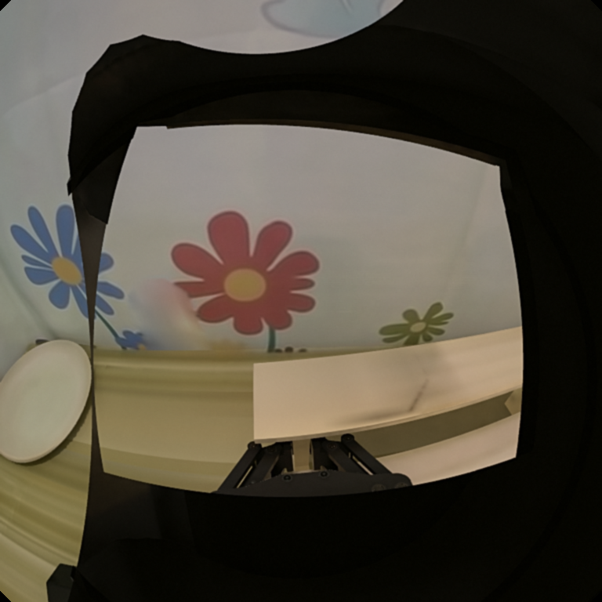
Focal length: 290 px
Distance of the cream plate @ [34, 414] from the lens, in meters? 0.252 m
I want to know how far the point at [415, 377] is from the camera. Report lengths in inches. 6.3 in
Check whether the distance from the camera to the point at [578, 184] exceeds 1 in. nope
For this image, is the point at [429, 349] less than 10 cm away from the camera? nope
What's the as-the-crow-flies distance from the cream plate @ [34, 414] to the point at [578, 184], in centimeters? 48.4 cm
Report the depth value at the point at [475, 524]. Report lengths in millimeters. 11 mm
